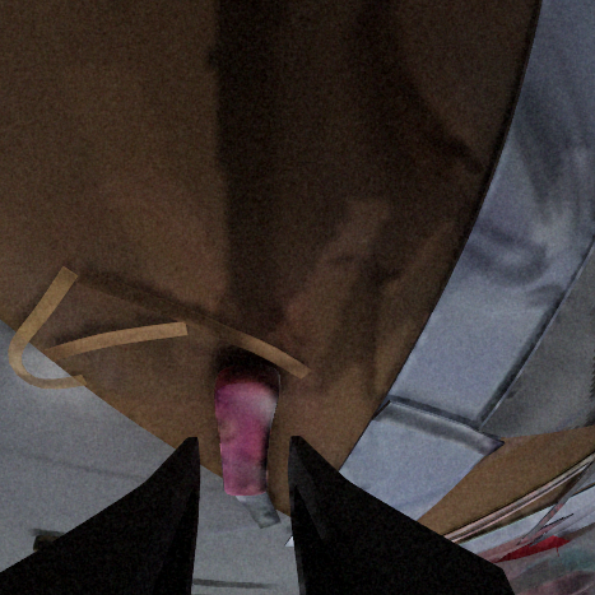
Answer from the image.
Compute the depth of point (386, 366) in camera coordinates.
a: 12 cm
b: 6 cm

a

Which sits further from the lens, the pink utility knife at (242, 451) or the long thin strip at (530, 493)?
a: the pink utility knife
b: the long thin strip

b

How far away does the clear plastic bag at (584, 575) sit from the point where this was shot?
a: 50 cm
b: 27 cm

b

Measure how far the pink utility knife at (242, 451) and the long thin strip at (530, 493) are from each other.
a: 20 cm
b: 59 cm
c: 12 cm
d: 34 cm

a

